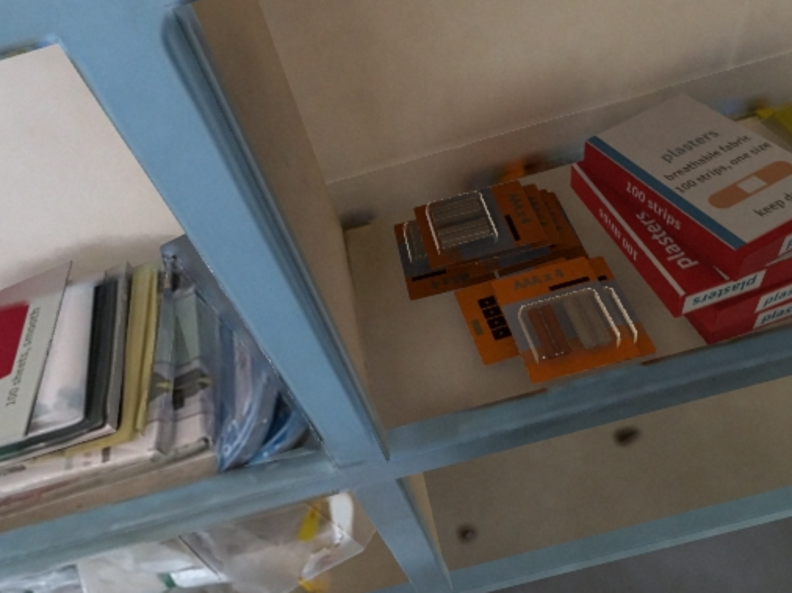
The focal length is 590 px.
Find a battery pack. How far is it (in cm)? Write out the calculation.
Pixel: (464, 221)
Edges: (422, 238), (531, 209)
Span in pixels = √((531 - 422)² + (238 - 209)²) = 113 px
Real span ≈ 10.2 cm
Depth = focal length · real span / span in pixels = 590 · 10.2 / 113 = 53.3 cm
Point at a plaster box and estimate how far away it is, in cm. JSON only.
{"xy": [683, 177], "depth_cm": 44.0}
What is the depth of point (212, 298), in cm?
51.4
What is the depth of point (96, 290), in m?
0.537
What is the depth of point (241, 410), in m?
0.464
